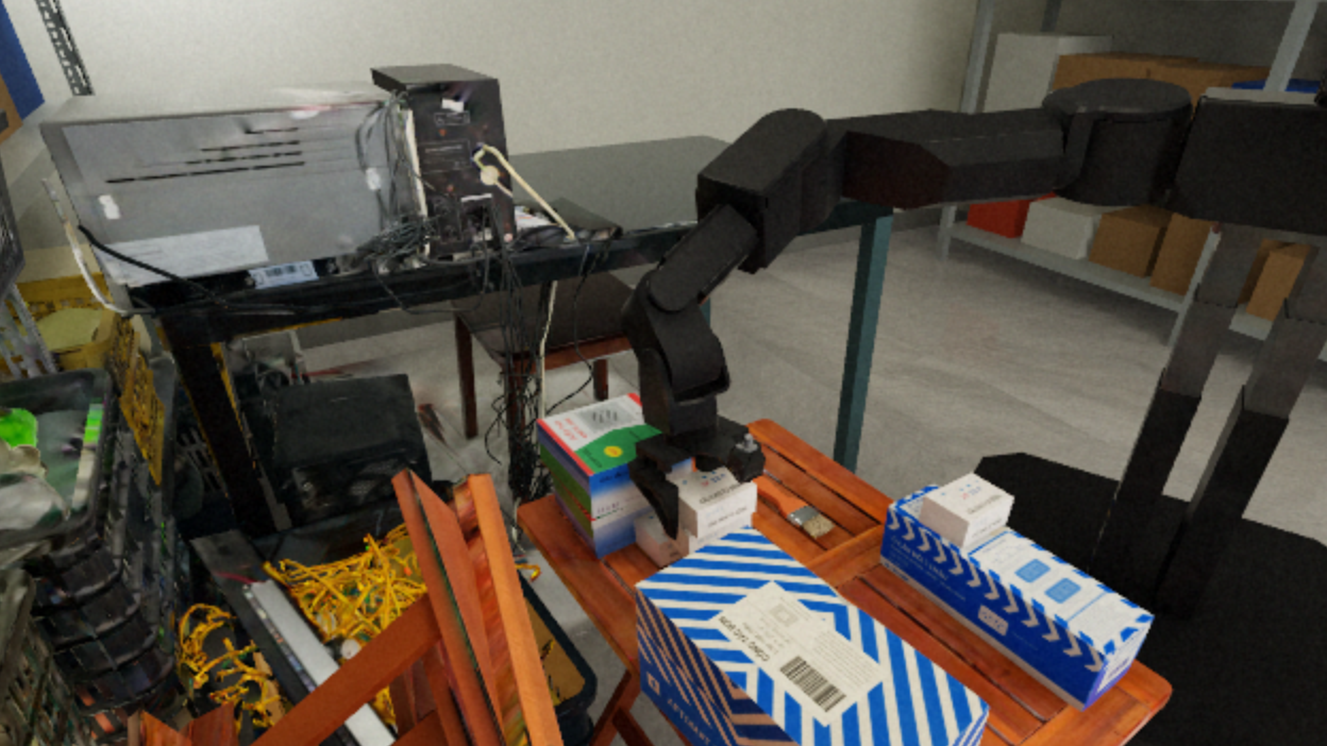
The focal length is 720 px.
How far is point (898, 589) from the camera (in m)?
0.779
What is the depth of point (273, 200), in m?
0.863
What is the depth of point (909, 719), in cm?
48.6
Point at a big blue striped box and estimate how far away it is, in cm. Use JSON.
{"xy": [898, 713], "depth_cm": 49.0}
